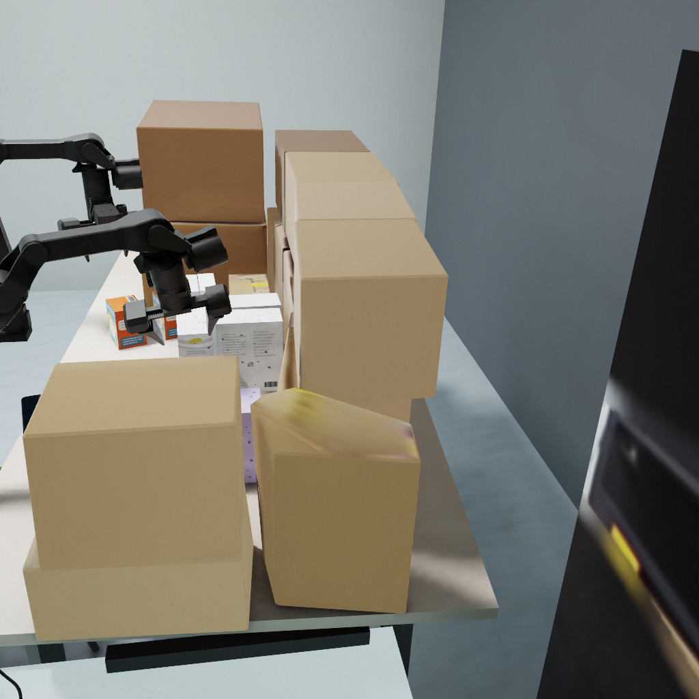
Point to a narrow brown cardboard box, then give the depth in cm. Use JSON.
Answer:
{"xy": [317, 478], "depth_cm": 93.5}

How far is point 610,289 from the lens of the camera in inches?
85.12

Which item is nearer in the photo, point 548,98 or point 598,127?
point 598,127

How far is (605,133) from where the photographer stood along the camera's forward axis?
7.061 ft

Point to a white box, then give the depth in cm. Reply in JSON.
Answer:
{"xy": [238, 299], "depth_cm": 159.4}

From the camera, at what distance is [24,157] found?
1.580m

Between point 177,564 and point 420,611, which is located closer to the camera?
point 177,564

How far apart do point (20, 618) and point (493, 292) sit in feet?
7.968

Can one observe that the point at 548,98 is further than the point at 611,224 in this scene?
Yes

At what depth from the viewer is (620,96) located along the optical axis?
206.8cm

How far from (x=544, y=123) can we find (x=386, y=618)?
201.1 cm

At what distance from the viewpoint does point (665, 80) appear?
1.858m

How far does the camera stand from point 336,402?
1.036 metres

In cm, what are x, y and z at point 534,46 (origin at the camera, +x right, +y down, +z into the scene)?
(65.6, -107.5, 260.8)

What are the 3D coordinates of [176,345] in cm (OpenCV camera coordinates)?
(-41.3, -0.9, 175.2)

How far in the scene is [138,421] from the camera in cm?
84.2

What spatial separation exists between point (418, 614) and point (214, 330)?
2.674 feet

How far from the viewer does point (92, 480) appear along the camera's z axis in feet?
2.764

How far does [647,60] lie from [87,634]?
186.9 centimetres
